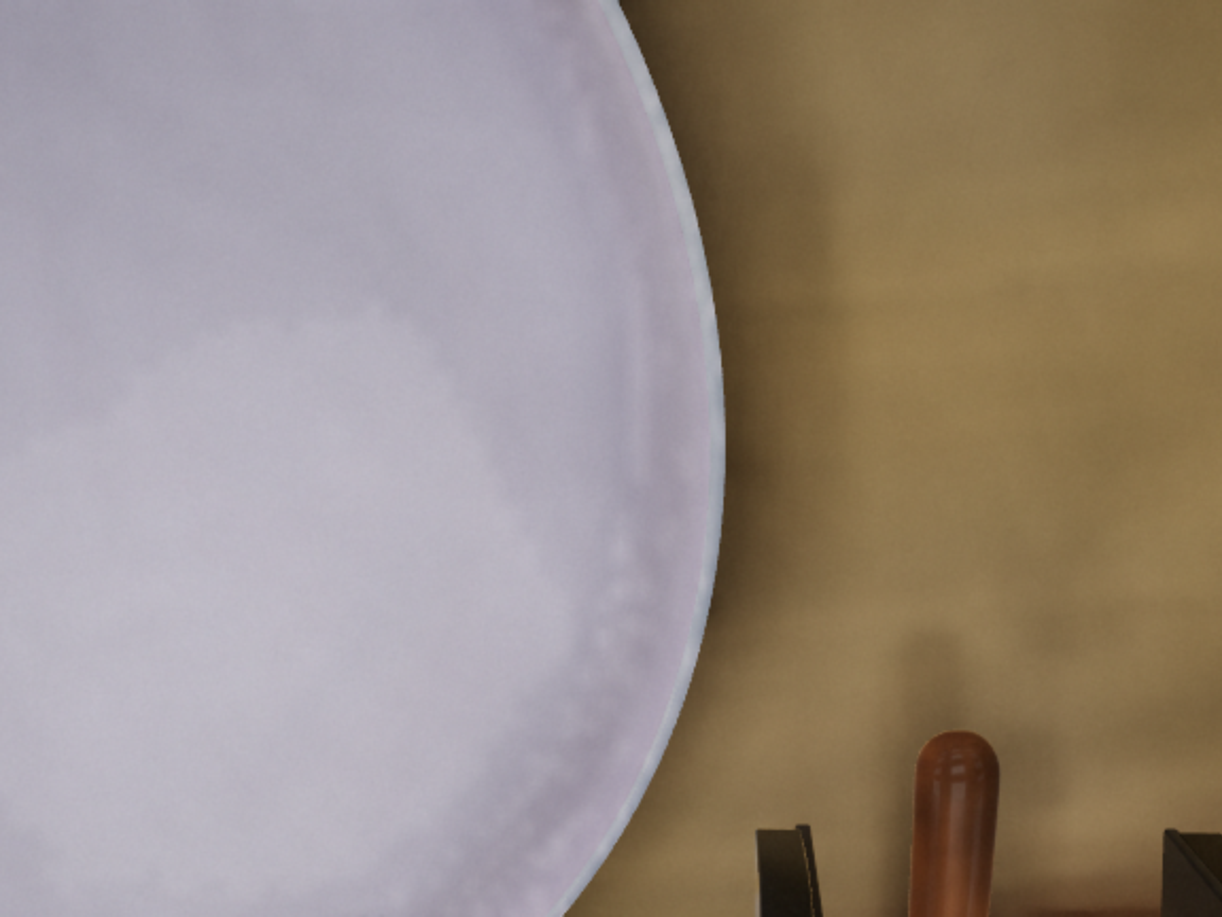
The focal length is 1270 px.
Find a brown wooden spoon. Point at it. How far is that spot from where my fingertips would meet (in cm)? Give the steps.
Where the fingertips would meet: at (979, 894), depth ≈ 16.3 cm
Brown wooden spoon: at (953, 782), depth ≈ 18.0 cm
Ahead = object depth − fingertip depth = 18.0 − 16.3 = 1.7 cm
Right of the fingertips ≈ 0.0 cm
Down from the fingertips ≈ -1.0 cm
Distance = √(ahead² + right² + down²) = √(1.7² + 0.0² + (-1.0)²) = 2.0 cm
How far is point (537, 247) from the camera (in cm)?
17.2
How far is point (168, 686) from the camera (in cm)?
19.5
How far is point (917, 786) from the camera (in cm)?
18.3
